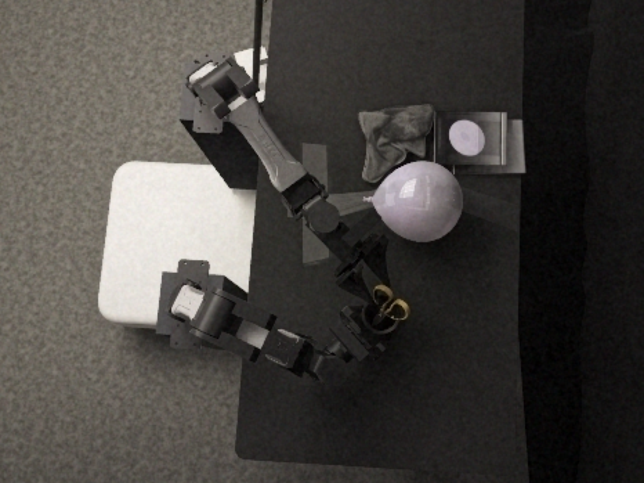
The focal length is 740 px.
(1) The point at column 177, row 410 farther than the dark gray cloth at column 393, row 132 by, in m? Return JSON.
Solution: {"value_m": 0.74}
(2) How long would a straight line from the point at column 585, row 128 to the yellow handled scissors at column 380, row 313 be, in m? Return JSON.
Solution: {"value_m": 1.23}
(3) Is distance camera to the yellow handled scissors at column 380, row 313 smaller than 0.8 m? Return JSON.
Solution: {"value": false}
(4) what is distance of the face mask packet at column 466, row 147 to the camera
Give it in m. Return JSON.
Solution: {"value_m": 1.68}
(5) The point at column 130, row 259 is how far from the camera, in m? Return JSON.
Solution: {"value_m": 2.33}
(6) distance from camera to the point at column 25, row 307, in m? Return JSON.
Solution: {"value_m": 2.56}
